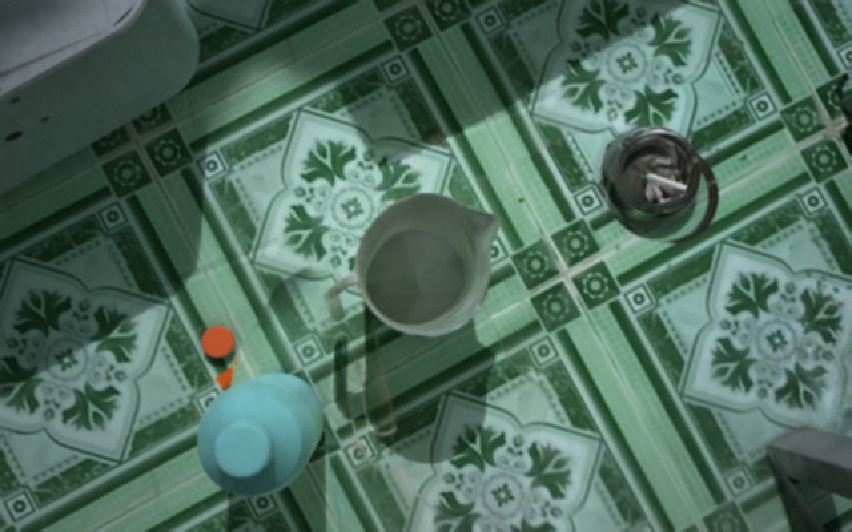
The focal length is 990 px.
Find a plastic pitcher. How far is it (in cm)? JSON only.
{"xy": [422, 285], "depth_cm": 93.9}
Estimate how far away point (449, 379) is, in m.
0.939
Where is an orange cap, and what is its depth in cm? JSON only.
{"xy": [221, 345], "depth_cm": 91.9}
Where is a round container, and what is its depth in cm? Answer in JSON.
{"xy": [621, 182], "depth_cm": 93.5}
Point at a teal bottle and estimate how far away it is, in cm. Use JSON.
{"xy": [256, 450], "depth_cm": 68.6}
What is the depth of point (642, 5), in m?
0.972
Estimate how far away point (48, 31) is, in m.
0.696
